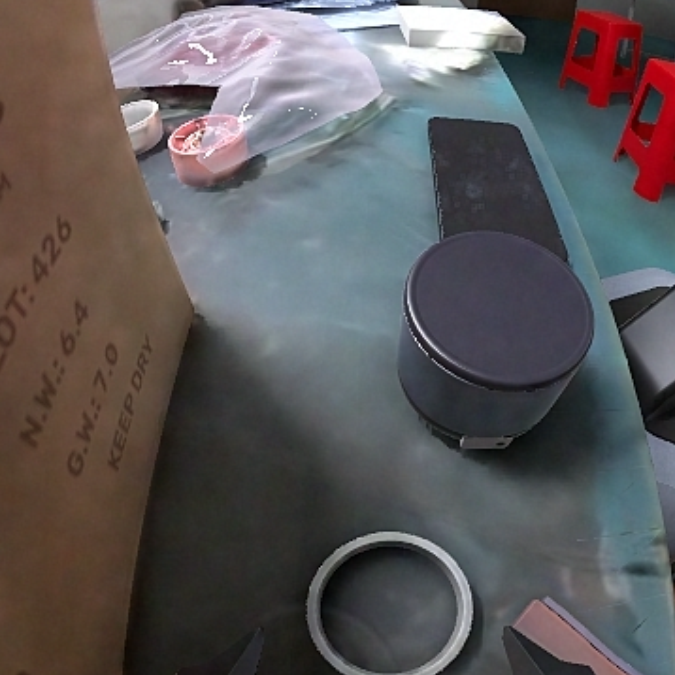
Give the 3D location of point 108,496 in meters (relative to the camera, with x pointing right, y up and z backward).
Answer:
(-0.081, -0.056, -0.141)

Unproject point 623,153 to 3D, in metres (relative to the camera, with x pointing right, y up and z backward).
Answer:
(1.166, 0.751, -1.512)

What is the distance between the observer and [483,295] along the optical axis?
0.16 metres

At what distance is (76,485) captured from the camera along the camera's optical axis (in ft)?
0.40

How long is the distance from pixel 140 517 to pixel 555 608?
0.16 meters

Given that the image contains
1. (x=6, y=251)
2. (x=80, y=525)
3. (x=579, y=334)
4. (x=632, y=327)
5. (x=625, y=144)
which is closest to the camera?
(x=6, y=251)

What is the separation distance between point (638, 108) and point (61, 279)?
1.92 m

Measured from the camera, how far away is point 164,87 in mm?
367

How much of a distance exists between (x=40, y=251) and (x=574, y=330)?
17.1 centimetres

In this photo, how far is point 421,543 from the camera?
14.9 cm

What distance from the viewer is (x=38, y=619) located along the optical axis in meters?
0.09

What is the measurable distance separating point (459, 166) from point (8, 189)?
0.26 meters

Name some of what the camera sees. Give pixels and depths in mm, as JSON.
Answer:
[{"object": "grey ring", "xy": [464, 602], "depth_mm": 135}, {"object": "clear plastic bag", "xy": [266, 83], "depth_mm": 271}]

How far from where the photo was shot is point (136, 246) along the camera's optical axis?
0.532 feet

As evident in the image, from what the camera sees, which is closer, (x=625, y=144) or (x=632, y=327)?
(x=632, y=327)

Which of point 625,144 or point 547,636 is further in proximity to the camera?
point 625,144

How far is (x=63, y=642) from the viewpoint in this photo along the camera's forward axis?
10.0cm

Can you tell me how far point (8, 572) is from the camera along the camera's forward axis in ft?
0.28
